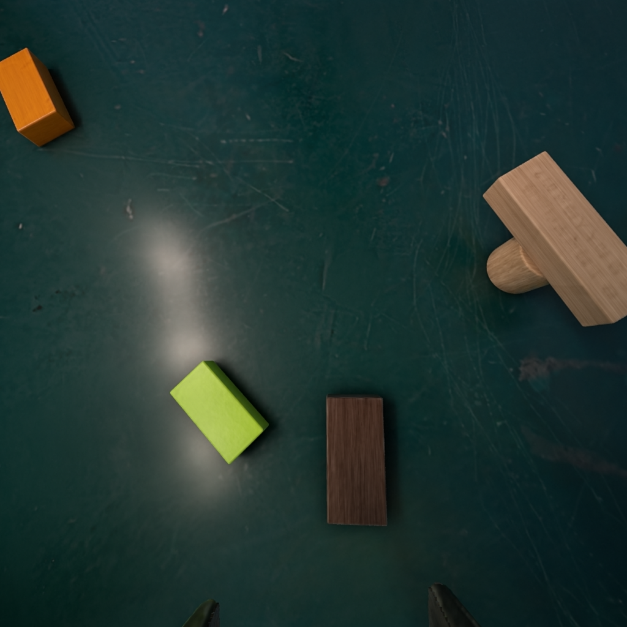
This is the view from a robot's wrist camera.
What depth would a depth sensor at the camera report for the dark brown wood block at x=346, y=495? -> 13.5cm.
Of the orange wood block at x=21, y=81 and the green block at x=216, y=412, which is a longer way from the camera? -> The orange wood block.
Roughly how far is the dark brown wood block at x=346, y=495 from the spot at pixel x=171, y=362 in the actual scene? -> 11.9cm.
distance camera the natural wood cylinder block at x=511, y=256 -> 13.8cm.
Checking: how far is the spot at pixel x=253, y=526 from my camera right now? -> 14.9cm.
